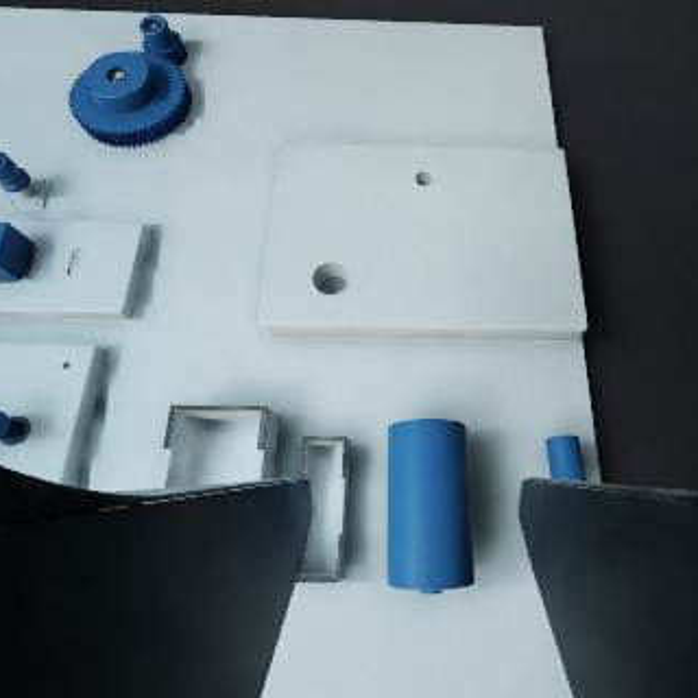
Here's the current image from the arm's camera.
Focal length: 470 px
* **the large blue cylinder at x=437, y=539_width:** 3 centimeters.
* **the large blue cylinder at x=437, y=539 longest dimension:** 6 centimeters.
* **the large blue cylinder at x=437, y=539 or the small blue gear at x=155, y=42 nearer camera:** The large blue cylinder.
